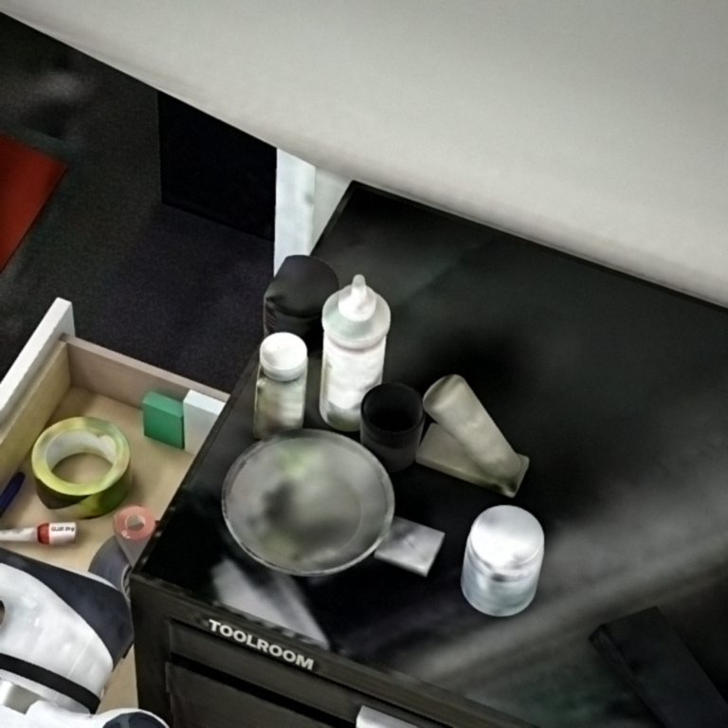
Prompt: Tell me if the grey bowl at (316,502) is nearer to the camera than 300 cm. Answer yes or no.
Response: yes

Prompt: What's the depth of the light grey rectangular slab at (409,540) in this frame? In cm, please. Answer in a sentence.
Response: That's 179 cm.

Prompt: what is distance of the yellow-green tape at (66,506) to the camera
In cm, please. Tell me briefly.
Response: Close to 244 cm.

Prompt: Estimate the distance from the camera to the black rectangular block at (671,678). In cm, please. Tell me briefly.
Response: Estimated at 171 cm.

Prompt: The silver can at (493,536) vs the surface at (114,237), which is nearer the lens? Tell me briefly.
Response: Looks like the silver can at (493,536).

